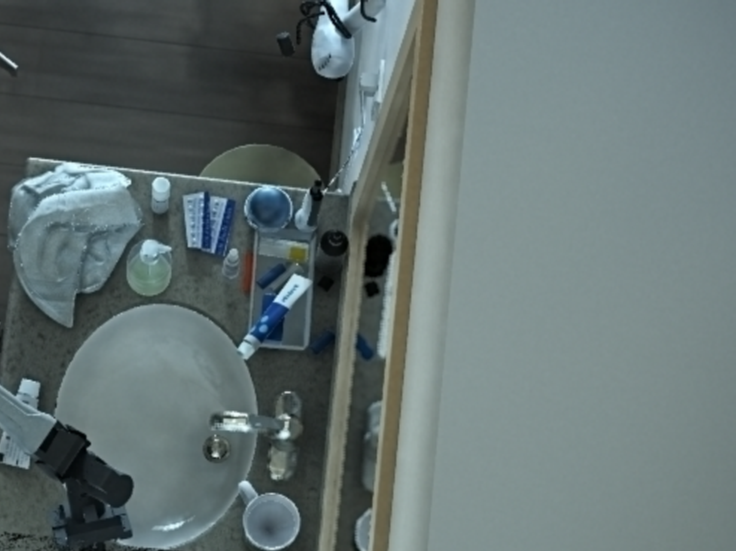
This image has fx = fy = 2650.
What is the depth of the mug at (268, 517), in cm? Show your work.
Real span ≈ 9.2 cm
Edges: (243, 520), (299, 515)
Span in the image = sqrt((299 - 243)^2 + (520 - 515)^2) = 56 px
Depth = focal length * real span / span in the image = 2650 * 9.2 / 56 = 435.4 cm
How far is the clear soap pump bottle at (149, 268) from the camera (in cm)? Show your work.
Real span ≈ 7.4 cm
Edges: (127, 268), (171, 268)
Span in the image = 171 - 127 = 44 px
Depth = focal length * real span / span in the image = 2650 * 7.4 / 44 = 445.7 cm
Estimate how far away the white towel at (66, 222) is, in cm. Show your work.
Real span ≈ 24.9 cm
Edges: (23, 288), (103, 168)
Span in the image = sqrt((103 - 23)^2 + (288 - 168)^2) = 144 px
Depth = focal length * real span / span in the image = 2650 * 24.9 / 144 = 458.2 cm
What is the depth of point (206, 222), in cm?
452.1
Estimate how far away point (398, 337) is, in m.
3.341
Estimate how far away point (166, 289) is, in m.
4.504
